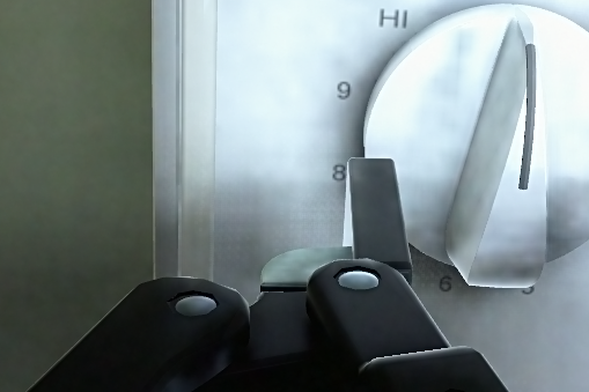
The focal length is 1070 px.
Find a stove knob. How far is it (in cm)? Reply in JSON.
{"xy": [509, 187], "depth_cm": 17.2}
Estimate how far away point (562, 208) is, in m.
0.19
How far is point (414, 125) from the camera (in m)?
0.18
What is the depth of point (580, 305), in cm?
21.0
